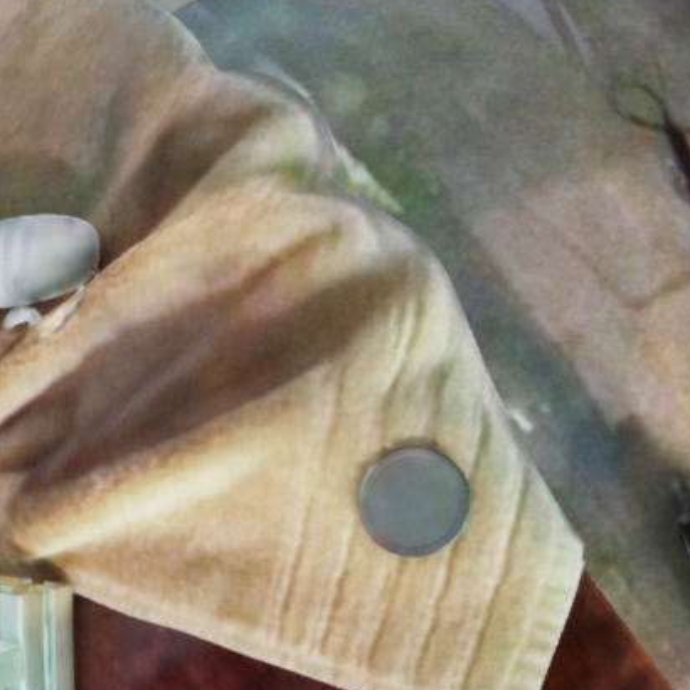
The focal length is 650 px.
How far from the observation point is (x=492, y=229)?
1070 millimetres

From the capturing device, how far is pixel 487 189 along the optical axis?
1.090 metres

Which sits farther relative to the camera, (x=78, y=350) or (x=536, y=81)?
(x=536, y=81)

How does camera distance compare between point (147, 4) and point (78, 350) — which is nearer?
point (78, 350)

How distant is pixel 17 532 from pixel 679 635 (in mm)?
967

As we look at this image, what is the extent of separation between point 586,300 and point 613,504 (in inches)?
13.17

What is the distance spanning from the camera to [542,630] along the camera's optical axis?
21.8cm

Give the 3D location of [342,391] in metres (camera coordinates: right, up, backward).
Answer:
(-0.001, -0.017, -0.238)

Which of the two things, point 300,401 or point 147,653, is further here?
point 147,653

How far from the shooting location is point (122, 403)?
10.14 inches

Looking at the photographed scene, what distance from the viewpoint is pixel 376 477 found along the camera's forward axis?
9.48 inches

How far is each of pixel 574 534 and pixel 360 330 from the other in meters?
0.111

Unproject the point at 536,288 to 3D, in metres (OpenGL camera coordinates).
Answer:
(0.303, 0.100, -1.029)

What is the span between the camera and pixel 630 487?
0.919 meters

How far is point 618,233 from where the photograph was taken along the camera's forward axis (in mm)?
1023

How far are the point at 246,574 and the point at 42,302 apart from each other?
157mm

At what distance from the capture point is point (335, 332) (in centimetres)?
23.7

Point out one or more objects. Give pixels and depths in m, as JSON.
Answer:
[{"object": "white vr controller", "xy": [39, 270], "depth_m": 0.267}]
